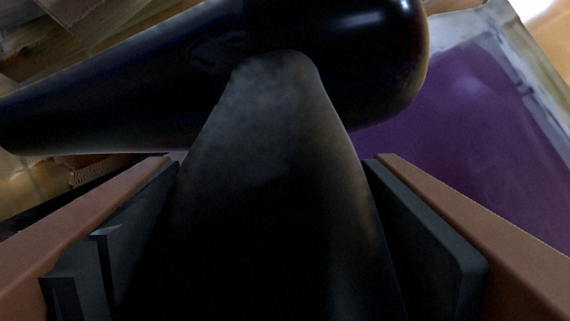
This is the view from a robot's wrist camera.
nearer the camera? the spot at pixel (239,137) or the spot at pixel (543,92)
The spot at pixel (239,137)
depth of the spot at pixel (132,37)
Approximately 6.3 inches
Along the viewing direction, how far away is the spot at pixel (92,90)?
Approximately 6.1 inches
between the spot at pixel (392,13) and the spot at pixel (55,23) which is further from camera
The spot at pixel (55,23)
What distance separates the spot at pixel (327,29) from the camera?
Approximately 5.1 inches
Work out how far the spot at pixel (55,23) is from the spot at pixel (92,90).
Approximately 8.2 inches
